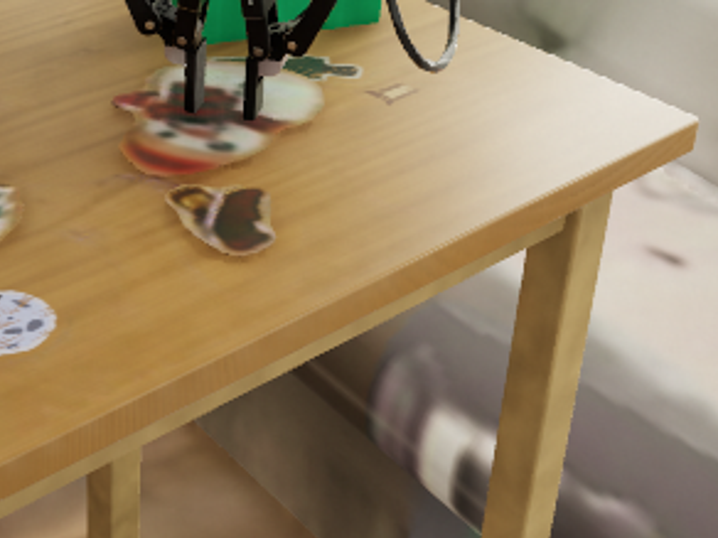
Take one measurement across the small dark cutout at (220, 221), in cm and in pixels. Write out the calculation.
Physical size ≈ 4.4 cm
Edges: (181, 221), (269, 221)
Apparent size = 269 - 181 = 88 px
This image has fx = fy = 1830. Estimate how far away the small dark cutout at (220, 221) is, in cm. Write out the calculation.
Depth = focal length × physical size / apparent size = 1830 × 4.4 / 88 = 91.5 cm
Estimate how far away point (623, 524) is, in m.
1.631
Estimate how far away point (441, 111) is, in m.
1.039
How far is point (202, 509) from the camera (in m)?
2.248
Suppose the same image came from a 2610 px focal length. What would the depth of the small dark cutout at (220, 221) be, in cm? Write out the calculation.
Depth = focal length × physical size / apparent size = 2610 × 4.4 / 88 = 130.5 cm
